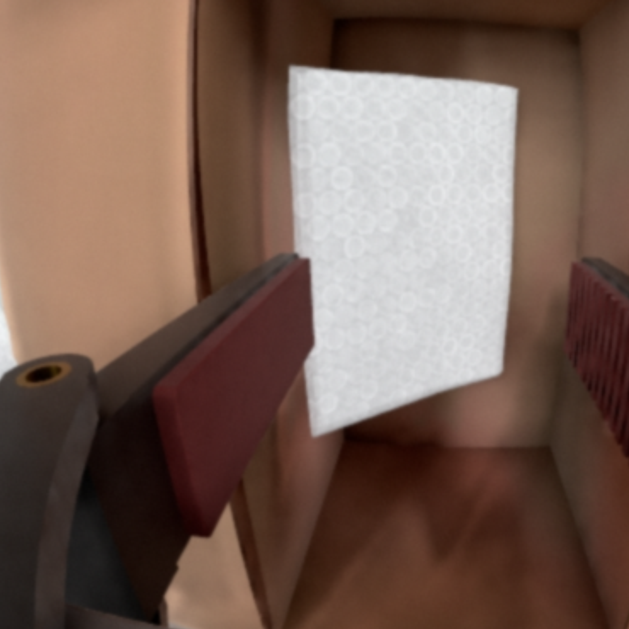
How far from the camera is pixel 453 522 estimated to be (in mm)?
197

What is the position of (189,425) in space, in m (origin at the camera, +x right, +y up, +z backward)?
(-0.015, -0.013, -0.061)

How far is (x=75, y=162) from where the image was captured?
10.7cm

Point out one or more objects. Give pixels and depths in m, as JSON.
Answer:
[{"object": "white textured sheet", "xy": [429, 167], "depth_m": 0.192}]

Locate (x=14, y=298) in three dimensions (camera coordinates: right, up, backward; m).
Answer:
(-0.075, 0.004, -0.121)

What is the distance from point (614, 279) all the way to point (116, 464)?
0.088 metres

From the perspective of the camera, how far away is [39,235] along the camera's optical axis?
114 mm

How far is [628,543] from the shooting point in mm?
125

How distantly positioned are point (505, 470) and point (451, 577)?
7.7cm

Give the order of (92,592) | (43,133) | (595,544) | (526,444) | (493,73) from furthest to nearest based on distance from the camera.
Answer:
(526,444) > (493,73) > (595,544) > (43,133) > (92,592)

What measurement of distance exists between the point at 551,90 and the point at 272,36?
12.5 cm

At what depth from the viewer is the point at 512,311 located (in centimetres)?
22.8

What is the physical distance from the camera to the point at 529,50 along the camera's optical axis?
0.193 meters

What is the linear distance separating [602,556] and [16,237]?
19.4cm

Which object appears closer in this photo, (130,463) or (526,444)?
(130,463)

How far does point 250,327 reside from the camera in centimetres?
8.3

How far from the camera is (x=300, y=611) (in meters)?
0.158

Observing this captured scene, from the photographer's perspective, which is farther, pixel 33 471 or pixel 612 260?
pixel 612 260
